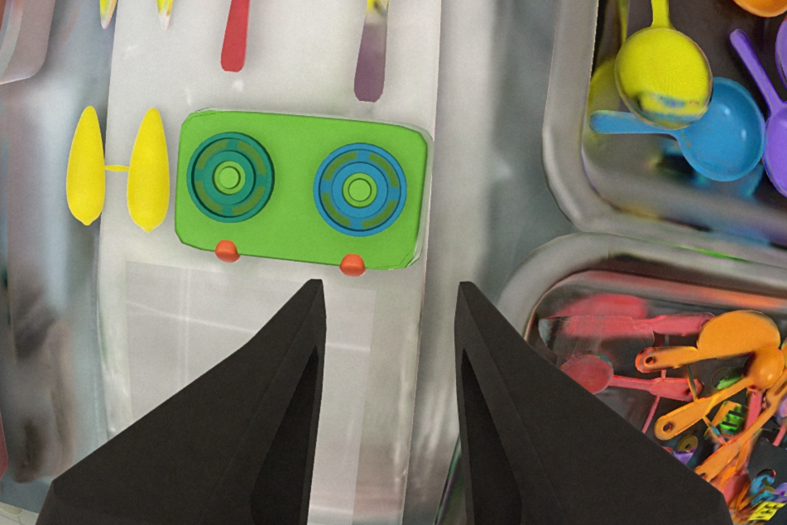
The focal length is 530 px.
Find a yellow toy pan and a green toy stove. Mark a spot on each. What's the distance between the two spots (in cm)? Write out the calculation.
Yellow toy pan: pixel (645, 73), depth ~ 16.9 cm
Green toy stove: pixel (379, 207), depth ~ 16.9 cm
Gap in the image plane ~ 10.9 cm
Depth gap = 16.9 - 16.9 = 0.0 cm
Distance = sqrt(gap in the image plane**2 + depth gap**2) = sqrt(10.9**2 + 0.0**2) = 10.9 cm
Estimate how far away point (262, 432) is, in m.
0.066
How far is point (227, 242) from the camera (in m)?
0.174
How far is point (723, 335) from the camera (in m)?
0.195
